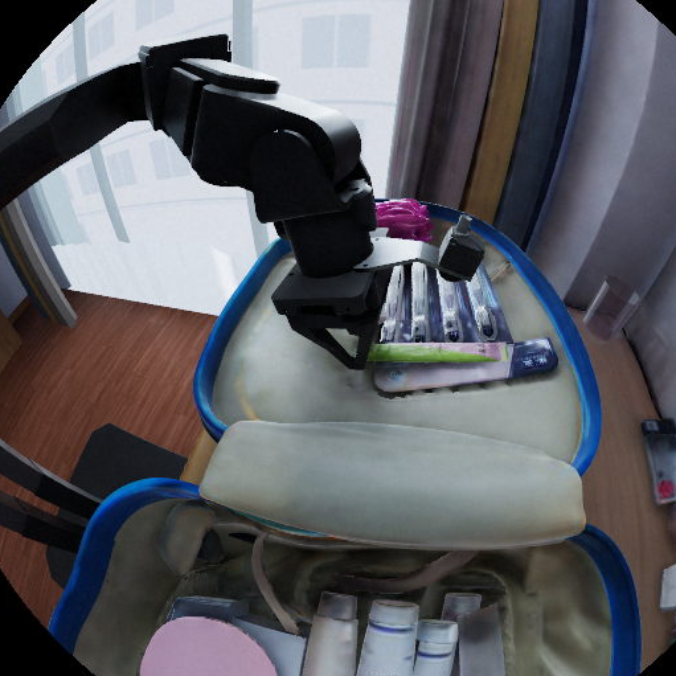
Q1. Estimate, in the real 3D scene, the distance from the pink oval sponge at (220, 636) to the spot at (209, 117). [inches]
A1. 11.8 inches

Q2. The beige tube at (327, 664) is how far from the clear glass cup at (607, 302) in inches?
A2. 19.8 inches

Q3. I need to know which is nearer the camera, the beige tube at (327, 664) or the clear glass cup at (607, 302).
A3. the beige tube

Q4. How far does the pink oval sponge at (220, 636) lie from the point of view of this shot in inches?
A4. 3.9 inches

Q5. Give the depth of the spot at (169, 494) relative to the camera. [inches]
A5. 5.0 inches

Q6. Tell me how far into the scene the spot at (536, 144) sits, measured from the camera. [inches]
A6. 13.7 inches

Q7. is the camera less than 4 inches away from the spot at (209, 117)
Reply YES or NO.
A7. NO

